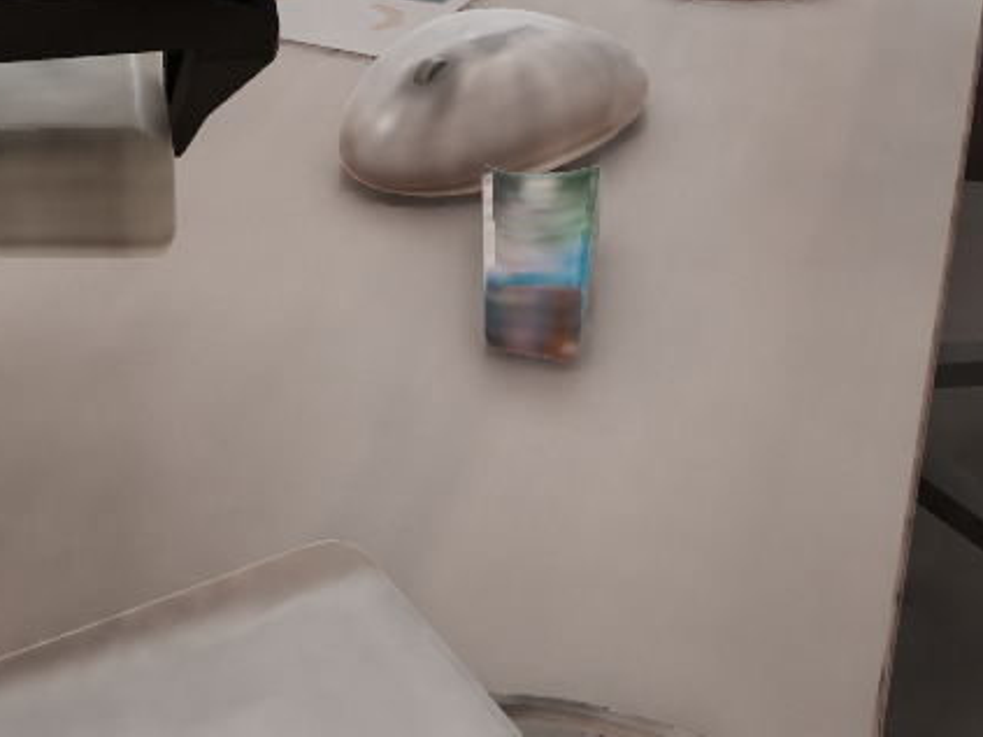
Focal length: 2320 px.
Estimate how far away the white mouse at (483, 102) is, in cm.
82.6
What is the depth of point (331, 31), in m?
0.899
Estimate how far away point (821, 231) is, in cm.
73.6
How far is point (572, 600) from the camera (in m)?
0.559
